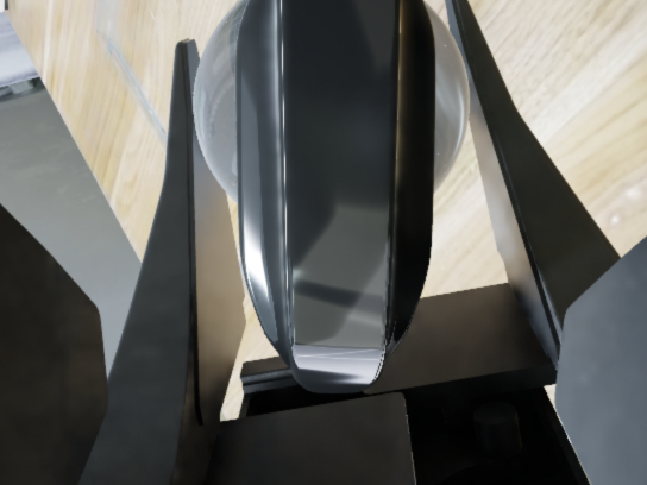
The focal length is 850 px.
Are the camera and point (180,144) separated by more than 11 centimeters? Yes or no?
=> Yes
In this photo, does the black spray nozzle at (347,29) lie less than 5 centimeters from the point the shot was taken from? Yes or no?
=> No
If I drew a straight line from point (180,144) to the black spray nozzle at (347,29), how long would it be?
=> About 9.3 centimeters
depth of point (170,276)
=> About 17.6 centimeters
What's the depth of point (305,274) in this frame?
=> About 11.6 centimeters
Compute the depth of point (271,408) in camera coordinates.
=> About 22.3 centimeters
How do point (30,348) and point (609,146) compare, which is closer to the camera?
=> Point (30,348)
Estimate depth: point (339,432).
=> About 17.2 centimeters
